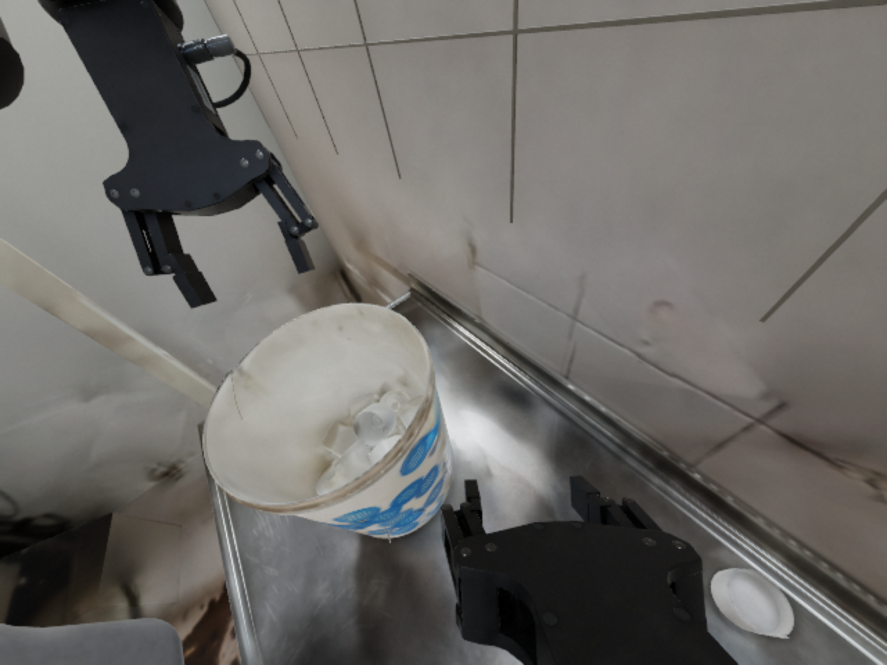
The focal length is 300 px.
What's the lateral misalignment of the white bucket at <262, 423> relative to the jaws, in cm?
left by 26.4 centimeters
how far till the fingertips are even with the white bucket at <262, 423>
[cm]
roughly 17.6 centimeters
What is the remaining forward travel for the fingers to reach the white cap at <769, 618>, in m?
roughly 0.147 meters
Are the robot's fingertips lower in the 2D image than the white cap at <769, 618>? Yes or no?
no
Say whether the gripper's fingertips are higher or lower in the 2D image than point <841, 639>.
higher
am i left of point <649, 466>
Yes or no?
yes
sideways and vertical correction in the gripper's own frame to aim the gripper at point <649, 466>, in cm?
right by 25.0 centimeters and down by 8.4 centimeters
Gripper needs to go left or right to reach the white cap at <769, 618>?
right
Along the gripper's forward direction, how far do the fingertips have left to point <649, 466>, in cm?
roughly 26.2 centimeters
